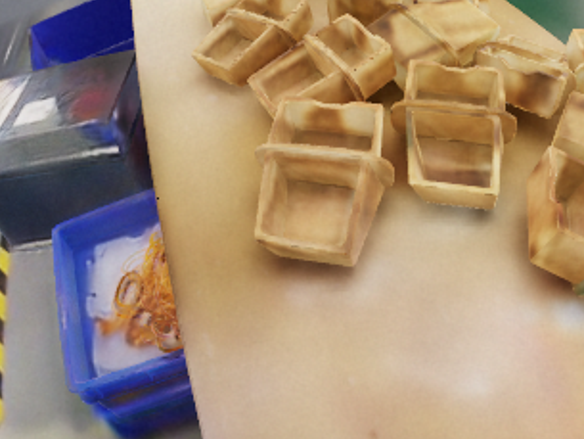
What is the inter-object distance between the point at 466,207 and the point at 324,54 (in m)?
0.132

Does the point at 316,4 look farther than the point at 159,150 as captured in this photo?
Yes

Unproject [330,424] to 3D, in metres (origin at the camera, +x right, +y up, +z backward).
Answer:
(0.016, -0.083, -0.193)

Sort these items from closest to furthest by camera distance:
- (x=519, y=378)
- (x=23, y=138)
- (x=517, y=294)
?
(x=519, y=378) < (x=517, y=294) < (x=23, y=138)

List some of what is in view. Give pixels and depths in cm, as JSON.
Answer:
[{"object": "blue crate", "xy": [117, 232], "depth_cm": 106.8}, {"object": "tan open box", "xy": [471, 127], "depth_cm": 26.9}]

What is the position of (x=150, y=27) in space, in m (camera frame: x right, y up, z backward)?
(-0.136, 0.187, -0.453)

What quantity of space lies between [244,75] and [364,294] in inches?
7.55

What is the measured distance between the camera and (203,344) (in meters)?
0.227

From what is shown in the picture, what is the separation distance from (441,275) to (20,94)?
46.63 inches

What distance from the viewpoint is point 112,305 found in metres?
0.938

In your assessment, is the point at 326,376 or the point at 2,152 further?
the point at 2,152

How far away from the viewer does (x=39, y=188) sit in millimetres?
1095

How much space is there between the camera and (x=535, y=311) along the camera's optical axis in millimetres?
215

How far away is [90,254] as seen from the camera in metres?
1.035

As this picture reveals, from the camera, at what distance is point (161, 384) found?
857mm

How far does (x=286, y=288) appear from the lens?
0.239 metres

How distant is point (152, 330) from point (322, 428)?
76.4 centimetres

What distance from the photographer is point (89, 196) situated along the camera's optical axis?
3.677 feet
